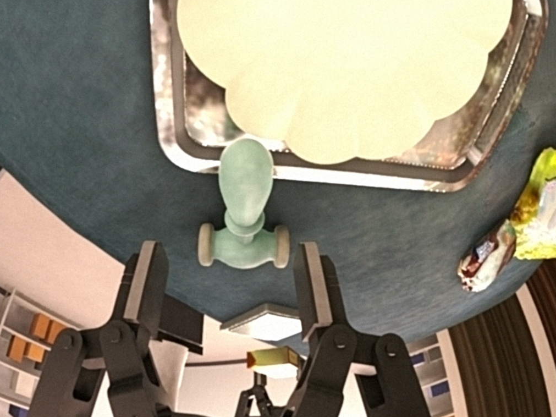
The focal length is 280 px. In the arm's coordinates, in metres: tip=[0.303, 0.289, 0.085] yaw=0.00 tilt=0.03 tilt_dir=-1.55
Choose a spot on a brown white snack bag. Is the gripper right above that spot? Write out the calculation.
Brown white snack bag: at (483, 254)
Going straight down, the gripper lands at: (231, 196)
Error right in the image ~ 0.312 m
Error up in the image ~ -0.132 m
Image right, in the arm's axes = (cos(yaw), sin(yaw)) = (cos(0.00), sin(0.00)) = (1.000, 0.000)
Image up, in the arm's axes = (-sin(yaw), cos(yaw)) = (0.000, 1.000)
Move = error right * image right + error up * image up = 0.312 * (1.000, 0.000) + (-0.132) * (0.000, 1.000) = (0.312, -0.132) m
New position = tip + move = (0.303, 0.289) + (0.312, -0.132) = (0.615, 0.157) m
Length of the move = sqrt(0.312**2 + (-0.132)**2) = 0.339 m
Lined up (within 0.02 m)? 0.339 >= 0.02, so no
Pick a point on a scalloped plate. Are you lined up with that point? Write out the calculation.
Scalloped plate: at (381, 14)
Going straight down, the gripper lands at: (231, 196)
Error right in the image ~ 0.075 m
Error up in the image ~ 0.092 m
Image right, in the arm's axes = (cos(yaw), sin(yaw)) = (cos(0.00), sin(0.00)) = (1.000, 0.000)
Image up, in the arm's axes = (-sin(yaw), cos(yaw)) = (0.000, 1.000)
Move = error right * image right + error up * image up = 0.075 * (1.000, 0.000) + 0.092 * (0.000, 1.000) = (0.075, 0.092) m
New position = tip + move = (0.303, 0.289) + (0.075, 0.092) = (0.378, 0.381) m
Length of the move = sqrt(0.075**2 + 0.092**2) = 0.119 m
Lined up (within 0.02 m)? 0.119 >= 0.02, so no
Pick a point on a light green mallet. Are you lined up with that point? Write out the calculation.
Light green mallet: at (252, 155)
Going straight down, the gripper lands at: (231, 196)
Error right in the image ~ 0.010 m
Error up in the image ~ 0.023 m
Image right, in the arm's axes = (cos(yaw), sin(yaw)) = (cos(0.00), sin(0.00)) = (1.000, 0.000)
Image up, in the arm's axes = (-sin(yaw), cos(yaw)) = (0.000, 1.000)
Move = error right * image right + error up * image up = 0.010 * (1.000, 0.000) + 0.023 * (0.000, 1.000) = (0.010, 0.023) m
New position = tip + move = (0.303, 0.289) + (0.010, 0.023) = (0.313, 0.312) m
Length of the move = sqrt(0.010**2 + 0.023**2) = 0.025 m
Lined up (within 0.02 m)? 0.025 >= 0.02, so no
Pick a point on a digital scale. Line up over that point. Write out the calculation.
Digital scale: at (255, 319)
Going straight down, the gripper lands at: (231, 196)
Error right in the image ~ 0.023 m
Error up in the image ~ -0.264 m
Image right, in the arm's axes = (cos(yaw), sin(yaw)) = (cos(0.00), sin(0.00)) = (1.000, 0.000)
Image up, in the arm's axes = (-sin(yaw), cos(yaw)) = (0.000, 1.000)
Move = error right * image right + error up * image up = 0.023 * (1.000, 0.000) + (-0.264) * (0.000, 1.000) = (0.023, -0.264) m
New position = tip + move = (0.303, 0.289) + (0.023, -0.264) = (0.326, 0.025) m
Length of the move = sqrt(0.023**2 + (-0.264)**2) = 0.265 m
Lined up before the move (within 0.02 m)? 0.265 >= 0.02, so no
